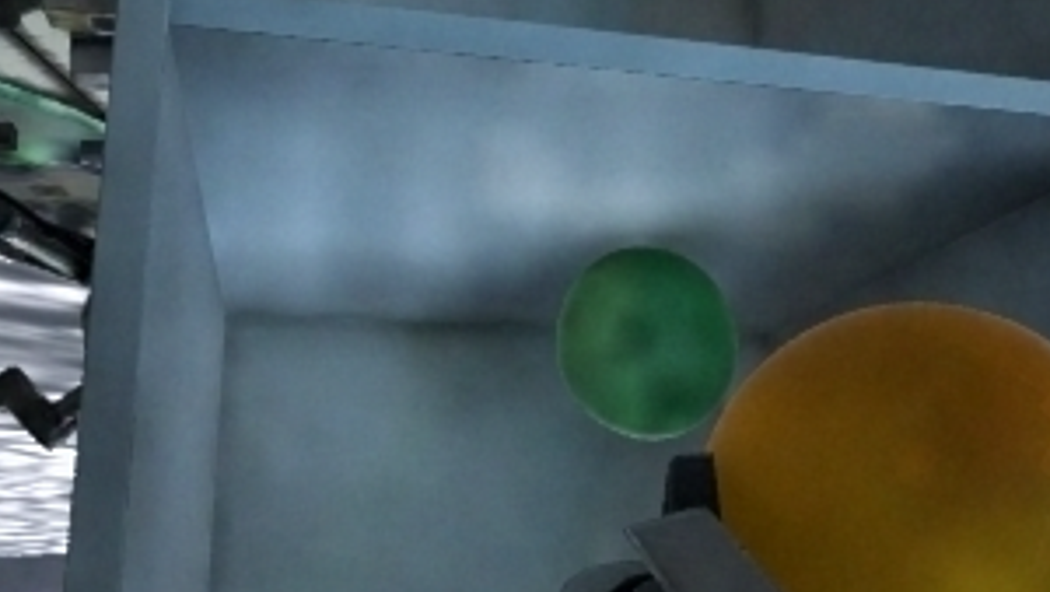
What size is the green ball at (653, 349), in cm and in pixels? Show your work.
Real size ≈ 6.0 cm
Endpoints: (581, 277), (713, 409)
Size in the image = √((713 - 581)² + (409 - 277)²) = 187 px
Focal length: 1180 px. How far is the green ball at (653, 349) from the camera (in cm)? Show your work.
Distance from the camera = focal length · real size / size in the image = 1180 · 6.0 / 187 = 37.9 cm
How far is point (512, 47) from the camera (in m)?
0.248
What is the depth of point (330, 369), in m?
0.485
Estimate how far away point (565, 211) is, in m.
0.354
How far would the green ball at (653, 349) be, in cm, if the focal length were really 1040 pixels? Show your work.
Distance from the camera = focal length · real size / size in the image = 1040 · 6.0 / 187 = 33.4 cm
